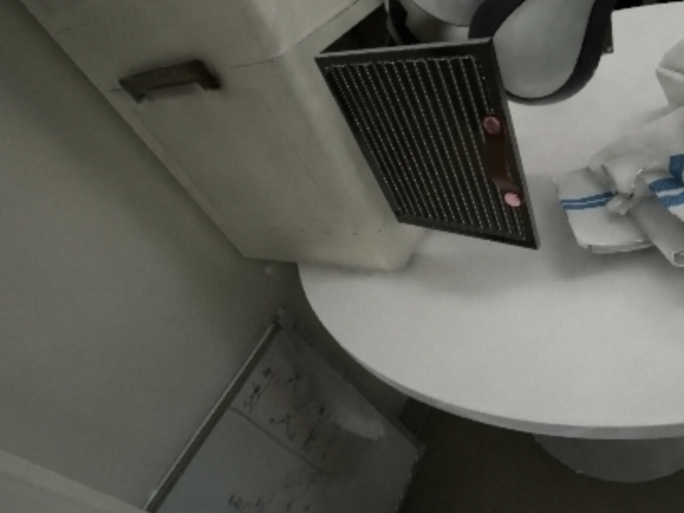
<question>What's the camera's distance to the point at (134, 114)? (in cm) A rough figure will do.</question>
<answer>59</answer>
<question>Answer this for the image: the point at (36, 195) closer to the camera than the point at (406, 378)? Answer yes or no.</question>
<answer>no</answer>
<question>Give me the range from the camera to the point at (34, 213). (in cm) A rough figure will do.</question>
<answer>59</answer>
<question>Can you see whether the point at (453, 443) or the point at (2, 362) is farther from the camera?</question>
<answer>point at (453, 443)</answer>
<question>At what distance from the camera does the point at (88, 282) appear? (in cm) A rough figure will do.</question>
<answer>63</answer>
